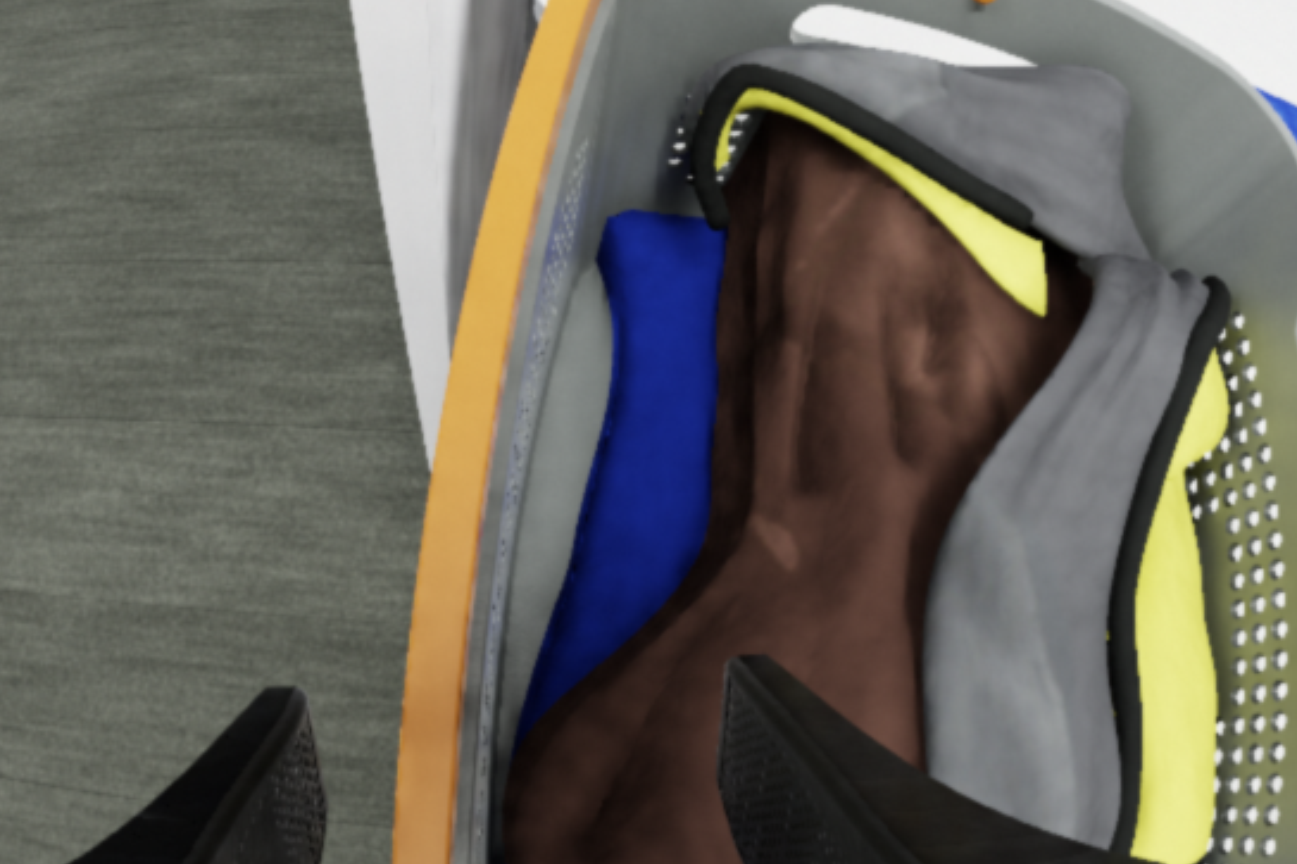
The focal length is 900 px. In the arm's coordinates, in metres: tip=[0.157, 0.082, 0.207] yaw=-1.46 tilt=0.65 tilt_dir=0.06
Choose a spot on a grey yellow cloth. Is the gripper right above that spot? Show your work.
Grey yellow cloth: pixel (1069, 667)
Where the gripper would land: (498, 737)
Gap right in the picture ≈ 0.163 m
Gap up in the picture ≈ 0.001 m
Picture right, in the arm's axes = (cos(yaw), sin(yaw)) = (cos(-1.46), sin(-1.46)) = (0.111, -0.994)
Picture up, in the arm's axes = (-sin(yaw), cos(yaw)) = (0.994, 0.111)
Move = gap right × picture right + gap up × picture up = 0.163 × (0.111, -0.994) + 0.001 × (0.994, 0.111) = (0.019, -0.162) m
Target = tip + move = (0.157, 0.082) + (0.019, -0.162) = (0.176, -0.080) m
Distance to move = √(0.019² + (-0.162)²) = 0.163 m
Lined up (within 0.02 m)? 0.163 ≥ 0.02, so no
